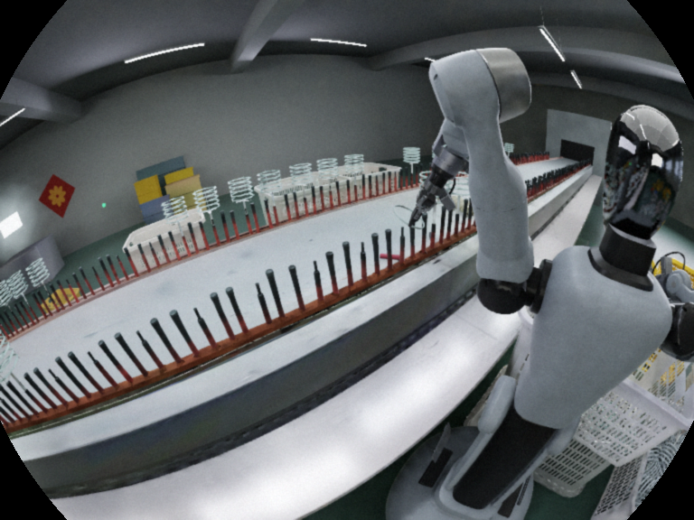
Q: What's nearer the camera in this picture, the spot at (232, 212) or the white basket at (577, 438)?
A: white basket at (577, 438)
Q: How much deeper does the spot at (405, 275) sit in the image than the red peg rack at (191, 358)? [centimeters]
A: 30.2
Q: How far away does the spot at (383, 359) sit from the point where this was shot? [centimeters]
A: 77.1
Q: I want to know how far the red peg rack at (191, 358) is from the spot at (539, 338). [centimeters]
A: 74.6
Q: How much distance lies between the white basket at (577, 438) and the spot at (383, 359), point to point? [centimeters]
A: 84.1
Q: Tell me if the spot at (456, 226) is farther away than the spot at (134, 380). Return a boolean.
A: true
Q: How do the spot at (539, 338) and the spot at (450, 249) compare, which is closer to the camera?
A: spot at (539, 338)
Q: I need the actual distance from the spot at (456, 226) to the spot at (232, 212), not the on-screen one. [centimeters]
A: 95.6
